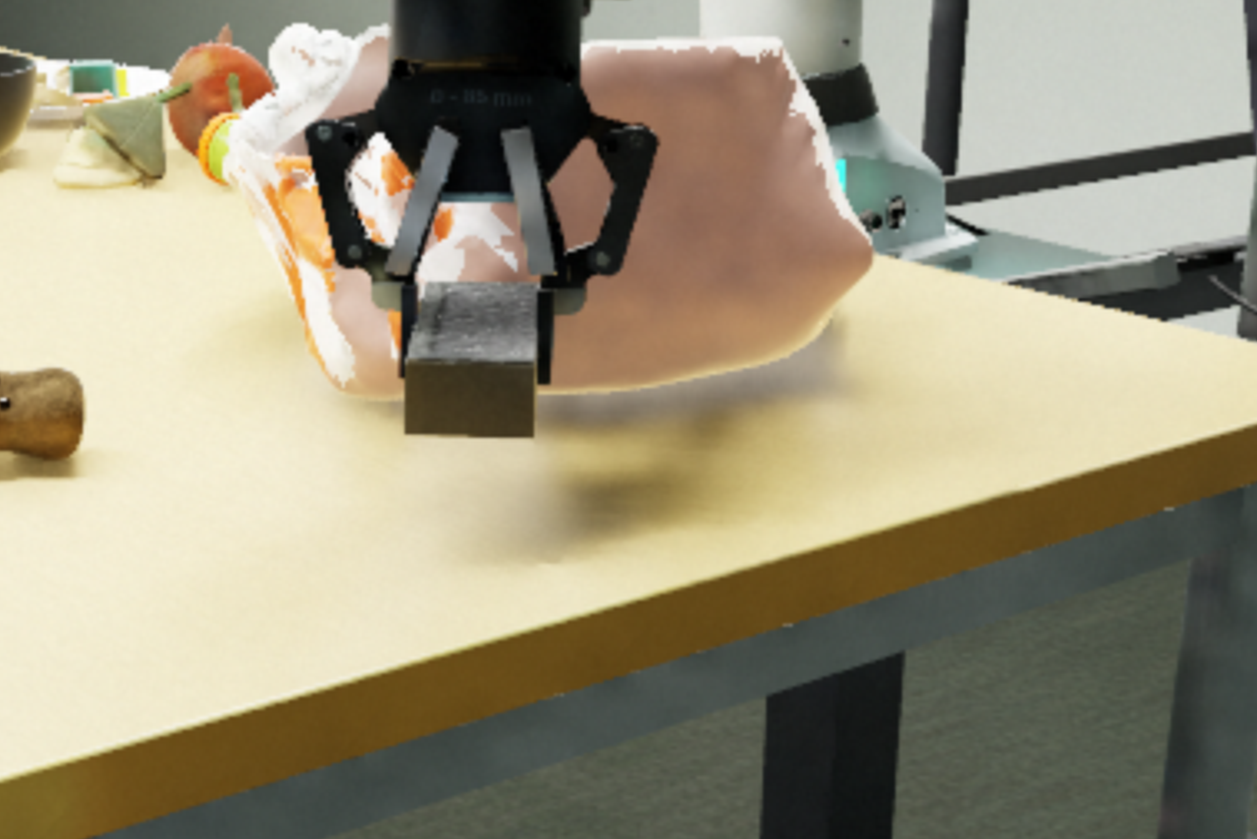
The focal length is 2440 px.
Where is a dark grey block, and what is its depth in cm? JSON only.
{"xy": [465, 323], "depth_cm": 96.9}
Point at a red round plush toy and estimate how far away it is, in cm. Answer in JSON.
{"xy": [223, 87], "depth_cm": 170.9}
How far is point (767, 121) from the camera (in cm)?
113.5
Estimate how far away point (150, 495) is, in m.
1.034
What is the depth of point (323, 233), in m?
1.142
